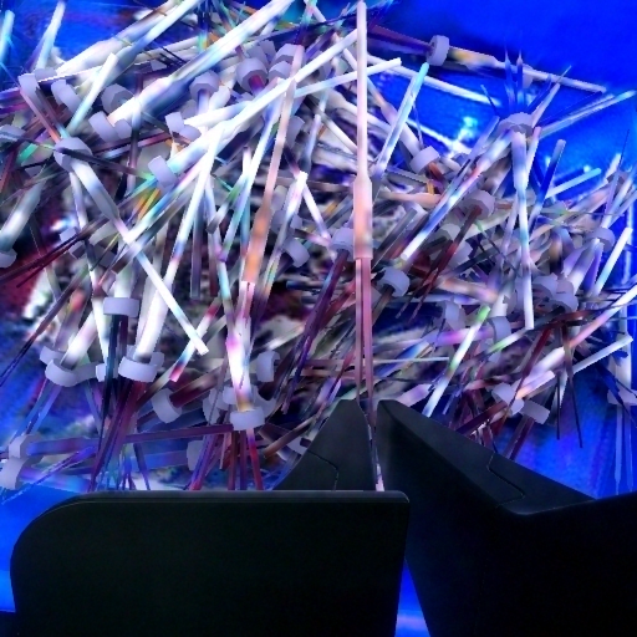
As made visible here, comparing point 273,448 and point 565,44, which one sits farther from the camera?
point 565,44

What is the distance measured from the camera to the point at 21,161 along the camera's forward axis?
14.2 cm

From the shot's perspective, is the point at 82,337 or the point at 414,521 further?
the point at 82,337

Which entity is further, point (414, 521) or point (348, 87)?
point (348, 87)

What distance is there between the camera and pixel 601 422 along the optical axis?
0.17 m

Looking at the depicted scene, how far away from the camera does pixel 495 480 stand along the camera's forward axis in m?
0.06

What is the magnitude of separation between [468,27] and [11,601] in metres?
0.23

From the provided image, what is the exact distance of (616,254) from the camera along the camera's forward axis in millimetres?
153

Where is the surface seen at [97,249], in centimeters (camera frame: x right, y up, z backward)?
(-6.6, 2.1, -13.6)

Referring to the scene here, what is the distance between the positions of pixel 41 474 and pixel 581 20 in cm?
22.8

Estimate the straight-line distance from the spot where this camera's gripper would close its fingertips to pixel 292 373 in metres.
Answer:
0.03

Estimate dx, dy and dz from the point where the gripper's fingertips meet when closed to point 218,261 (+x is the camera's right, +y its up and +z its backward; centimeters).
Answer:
(-3.8, 4.0, -1.7)

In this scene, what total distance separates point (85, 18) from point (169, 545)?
0.648 ft

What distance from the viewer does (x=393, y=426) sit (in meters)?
0.09

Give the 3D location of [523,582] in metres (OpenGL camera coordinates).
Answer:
(0.023, -0.030, -0.052)

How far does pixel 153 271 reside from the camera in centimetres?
12.1

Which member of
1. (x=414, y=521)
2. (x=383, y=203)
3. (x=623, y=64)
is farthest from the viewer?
(x=623, y=64)

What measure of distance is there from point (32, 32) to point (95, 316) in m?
0.11

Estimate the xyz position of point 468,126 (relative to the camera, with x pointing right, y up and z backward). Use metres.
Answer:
(0.054, 0.070, -0.167)

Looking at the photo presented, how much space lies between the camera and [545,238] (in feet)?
0.53

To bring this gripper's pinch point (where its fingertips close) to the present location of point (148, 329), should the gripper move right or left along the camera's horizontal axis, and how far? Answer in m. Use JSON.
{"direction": "left", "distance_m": 0.055}

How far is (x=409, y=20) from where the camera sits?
16.5 cm

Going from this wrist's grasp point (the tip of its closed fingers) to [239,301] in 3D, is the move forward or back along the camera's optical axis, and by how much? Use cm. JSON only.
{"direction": "forward", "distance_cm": 2.0}

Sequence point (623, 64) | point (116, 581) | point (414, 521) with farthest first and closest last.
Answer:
point (623, 64)
point (414, 521)
point (116, 581)

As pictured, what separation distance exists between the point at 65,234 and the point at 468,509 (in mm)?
128

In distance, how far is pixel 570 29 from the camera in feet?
0.53

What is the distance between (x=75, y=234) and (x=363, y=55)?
0.09 metres
